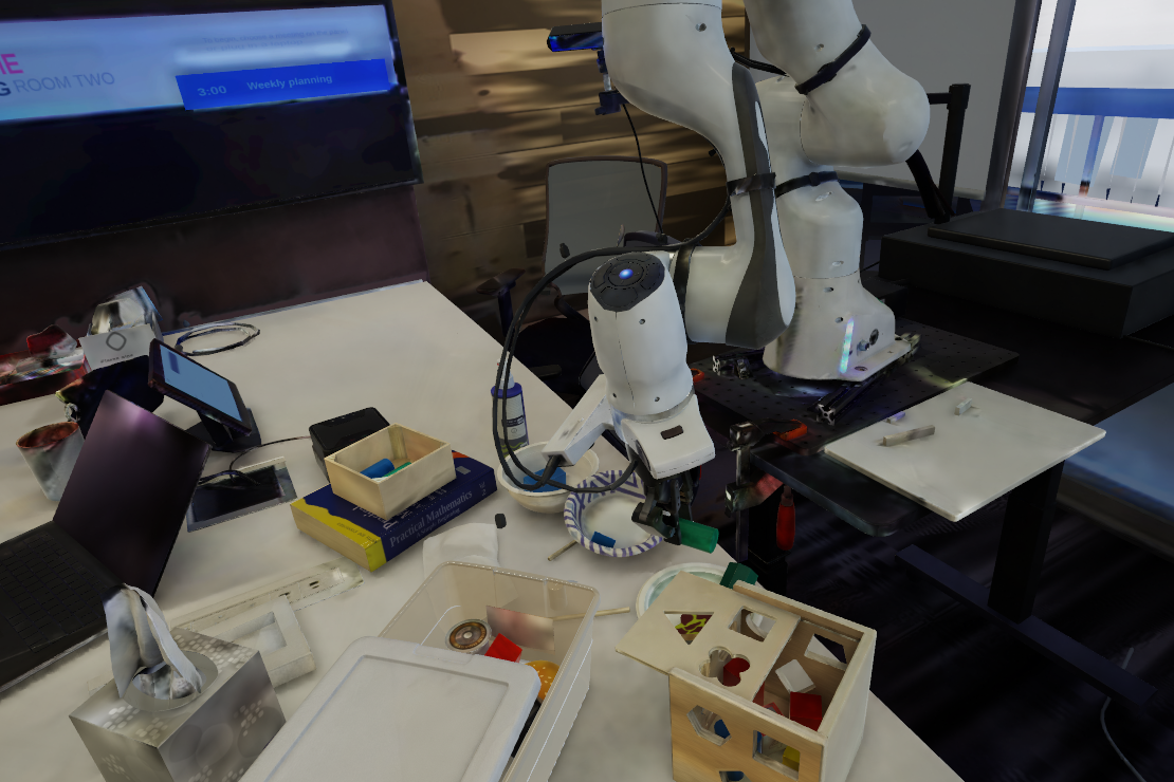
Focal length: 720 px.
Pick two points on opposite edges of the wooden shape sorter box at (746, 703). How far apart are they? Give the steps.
Physical span ~ 23.8 cm
Endpoints: (615, 650), (857, 749)
Span in the image = sqrt((857 - 615)**2 + (749 - 650)**2) = 261 px
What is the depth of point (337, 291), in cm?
211.4
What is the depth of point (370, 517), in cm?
101.9
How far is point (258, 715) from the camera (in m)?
0.696
